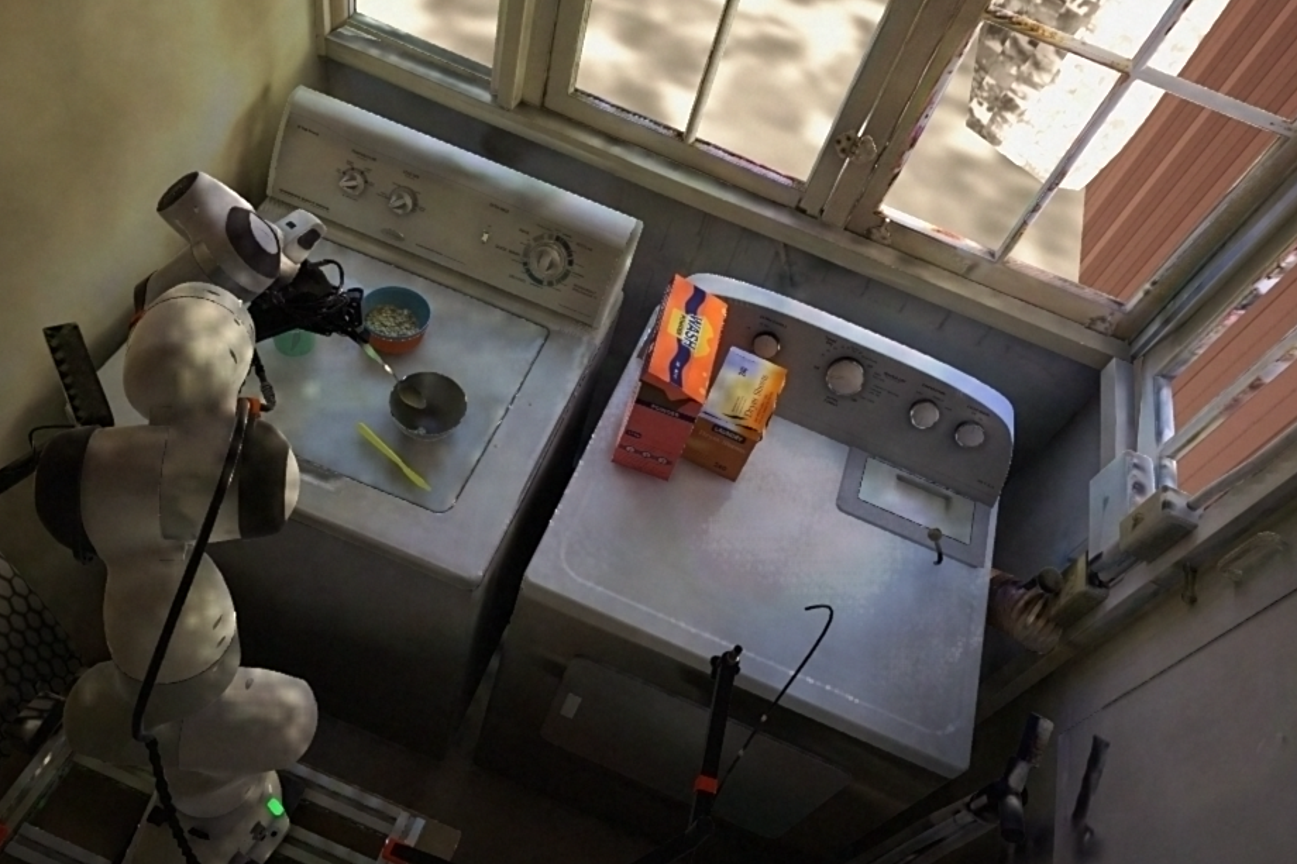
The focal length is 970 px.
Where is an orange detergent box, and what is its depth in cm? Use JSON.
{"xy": [652, 439], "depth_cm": 155.6}
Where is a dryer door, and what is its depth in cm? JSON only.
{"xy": [656, 744], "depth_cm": 171.0}
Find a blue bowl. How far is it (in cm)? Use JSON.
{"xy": [403, 299], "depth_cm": 169.2}
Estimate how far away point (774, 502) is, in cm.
165.5
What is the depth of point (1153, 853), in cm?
122.3
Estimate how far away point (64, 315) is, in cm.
147.7
